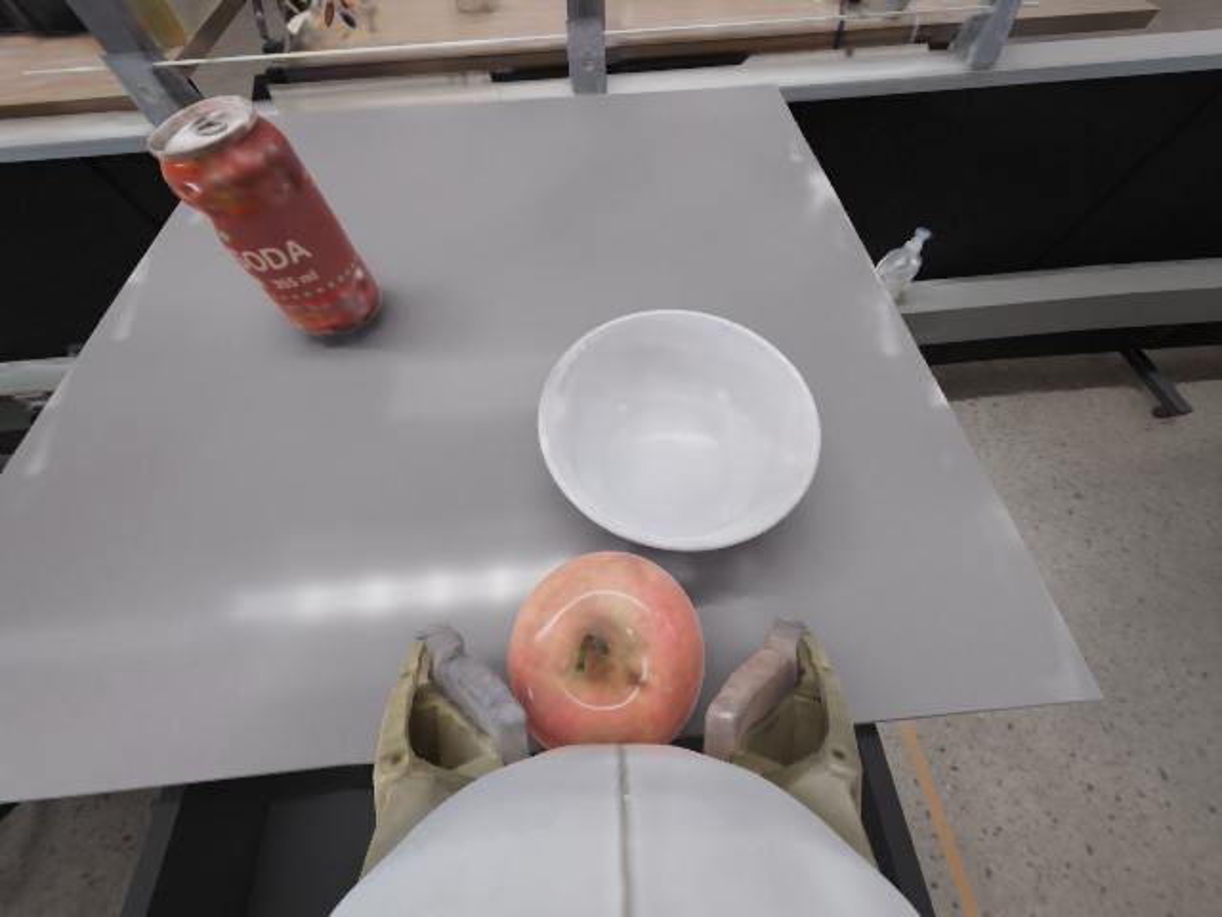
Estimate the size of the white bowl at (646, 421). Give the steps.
Physical size ≈ 12.9 cm
Edge pixels: (538, 429), (820, 429)
Size in the image = 820 - 538 = 282 px
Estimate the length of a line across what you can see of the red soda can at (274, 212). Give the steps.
Physical size ≈ 6.4 cm
Edge pixels: (229, 253), (313, 179)
Size in the image = √((313 - 229)² + (253 - 179)²) = 112 px
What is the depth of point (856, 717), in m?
0.193
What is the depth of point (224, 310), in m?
0.314
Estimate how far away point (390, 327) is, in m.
0.306
